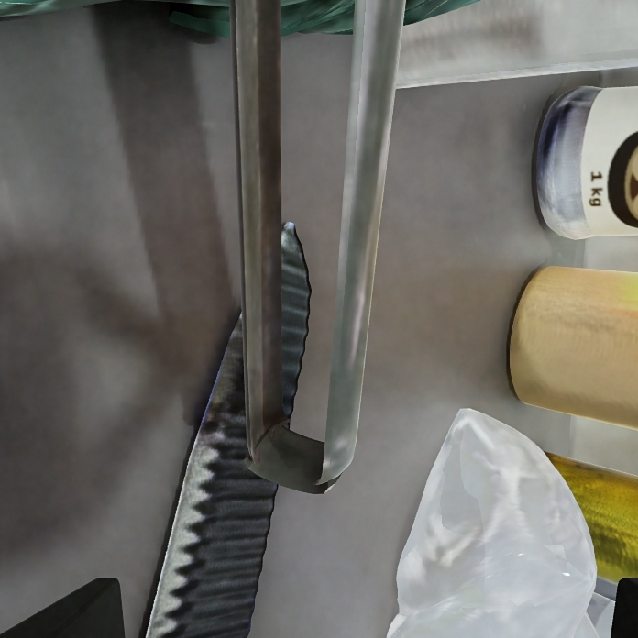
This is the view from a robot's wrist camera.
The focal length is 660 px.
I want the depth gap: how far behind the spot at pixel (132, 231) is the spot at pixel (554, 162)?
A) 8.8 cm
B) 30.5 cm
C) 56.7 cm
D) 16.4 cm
D
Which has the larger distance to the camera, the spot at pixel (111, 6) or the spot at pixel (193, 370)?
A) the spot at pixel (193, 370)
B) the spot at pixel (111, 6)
A
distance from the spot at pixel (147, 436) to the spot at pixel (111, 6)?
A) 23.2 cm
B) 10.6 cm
B
